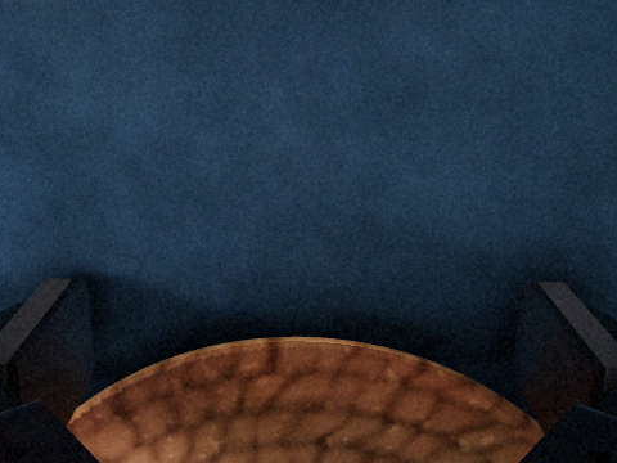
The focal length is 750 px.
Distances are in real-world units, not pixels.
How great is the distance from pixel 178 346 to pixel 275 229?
3.3 centimetres

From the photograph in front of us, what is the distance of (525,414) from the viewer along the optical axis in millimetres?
154

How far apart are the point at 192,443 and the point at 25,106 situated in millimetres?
74

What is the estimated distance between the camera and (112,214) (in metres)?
0.144

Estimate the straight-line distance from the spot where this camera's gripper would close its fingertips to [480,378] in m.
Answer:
0.039

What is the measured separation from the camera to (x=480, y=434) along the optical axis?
15.3 centimetres

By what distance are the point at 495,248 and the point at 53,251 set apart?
8.7 cm

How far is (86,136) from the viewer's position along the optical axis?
13.9 cm

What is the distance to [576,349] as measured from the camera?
0.384ft

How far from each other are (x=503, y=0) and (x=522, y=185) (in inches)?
1.35

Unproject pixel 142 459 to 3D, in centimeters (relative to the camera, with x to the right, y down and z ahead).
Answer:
(-3.5, 4.7, 15.5)

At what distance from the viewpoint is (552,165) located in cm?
14.1

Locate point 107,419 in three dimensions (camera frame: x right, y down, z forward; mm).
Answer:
(-41, 39, 152)

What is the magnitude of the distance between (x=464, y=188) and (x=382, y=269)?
0.88 inches

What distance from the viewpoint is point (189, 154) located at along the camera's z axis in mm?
140

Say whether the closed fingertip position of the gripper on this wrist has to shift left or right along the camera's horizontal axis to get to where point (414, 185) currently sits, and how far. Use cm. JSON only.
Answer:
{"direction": "right", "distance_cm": 2.1}

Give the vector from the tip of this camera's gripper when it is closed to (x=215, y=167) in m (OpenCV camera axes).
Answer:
(-0.017, -0.029, -0.013)

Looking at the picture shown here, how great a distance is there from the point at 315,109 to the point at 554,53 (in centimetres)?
4.4

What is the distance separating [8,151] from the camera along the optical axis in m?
0.140

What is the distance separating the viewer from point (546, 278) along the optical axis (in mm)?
149

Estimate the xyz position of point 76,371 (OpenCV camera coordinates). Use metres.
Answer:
(-0.043, 0.026, 0.138)
